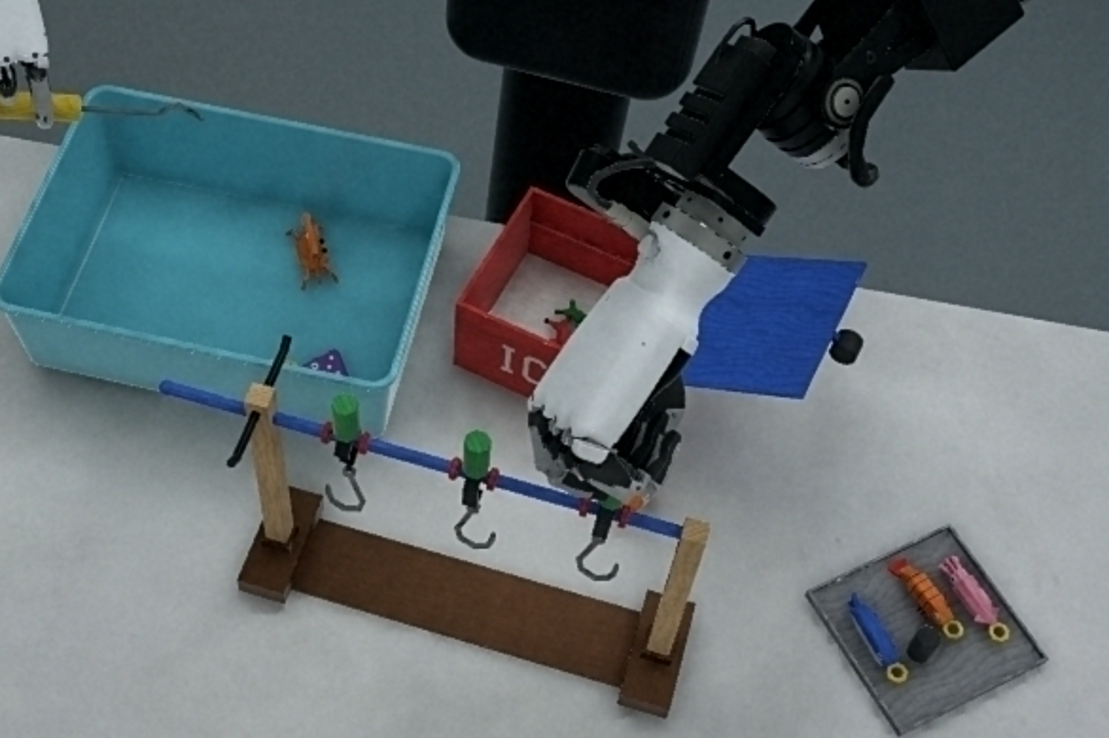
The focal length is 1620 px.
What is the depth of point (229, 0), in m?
2.527
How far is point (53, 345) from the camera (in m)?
1.237
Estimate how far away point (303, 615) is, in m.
1.170
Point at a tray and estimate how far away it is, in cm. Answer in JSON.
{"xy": [954, 663], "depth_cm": 115.6}
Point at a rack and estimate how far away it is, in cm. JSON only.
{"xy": [335, 570], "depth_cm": 118.5}
